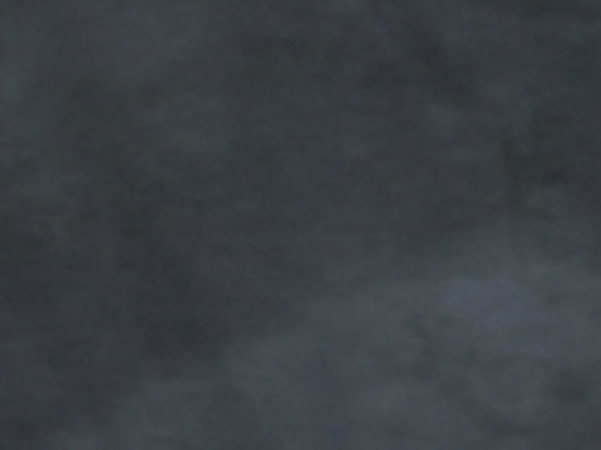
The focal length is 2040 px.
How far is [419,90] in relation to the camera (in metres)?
0.310

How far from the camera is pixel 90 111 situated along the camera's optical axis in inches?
12.69

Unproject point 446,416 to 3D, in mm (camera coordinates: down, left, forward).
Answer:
(32, -24, 340)

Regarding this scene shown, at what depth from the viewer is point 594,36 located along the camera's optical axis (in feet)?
0.986

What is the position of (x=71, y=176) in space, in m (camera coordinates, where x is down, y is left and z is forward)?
(-0.008, 0.037, 0.329)

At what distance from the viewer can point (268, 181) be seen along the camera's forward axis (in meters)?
0.323

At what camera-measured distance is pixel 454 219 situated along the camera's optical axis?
32.0cm

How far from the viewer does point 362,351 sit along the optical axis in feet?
1.103

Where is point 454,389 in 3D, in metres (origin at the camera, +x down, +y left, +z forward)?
(0.027, -0.025, 0.337)

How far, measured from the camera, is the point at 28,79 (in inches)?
12.66

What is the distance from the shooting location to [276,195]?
0.324 meters

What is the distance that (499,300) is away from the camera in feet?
1.071
